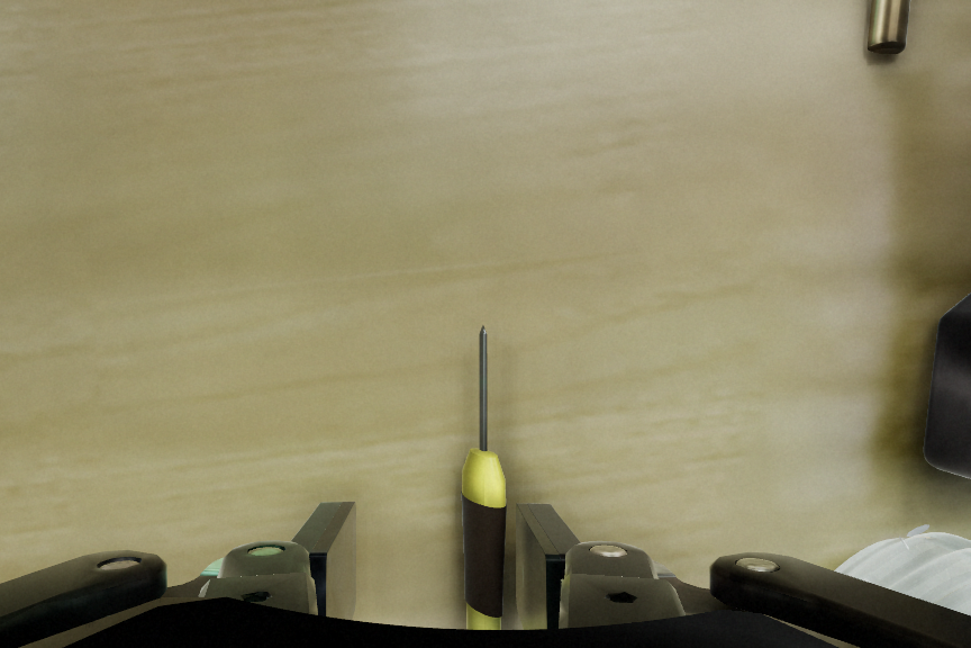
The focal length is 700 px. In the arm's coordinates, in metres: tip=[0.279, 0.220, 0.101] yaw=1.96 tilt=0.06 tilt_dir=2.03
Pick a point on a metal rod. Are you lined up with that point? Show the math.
Metal rod: pixel (888, 39)
Where the gripper would land: (433, 536)
Offset right in the image ≈ 0.105 m
Offset up in the image ≈ 0.113 m
Image right, in the arm's axes = (cos(yaw), sin(yaw)) = (cos(1.96), sin(1.96)) = (-0.379, 0.925)
Image up, in the arm's axes = (-sin(yaw), cos(yaw)) = (-0.925, -0.379)
Move = offset right × image right + offset up × image up = 0.105 × (-0.379, 0.925) + 0.113 × (-0.925, -0.379) = (-0.144, 0.054) m
Target = tip + move = (0.279, 0.220) + (-0.144, 0.054) = (0.135, 0.274) m
Length of the move = √((-0.144)² + 0.054²) = 0.154 m
Lined up (within 0.02 m)? 0.154 ≥ 0.02, so no
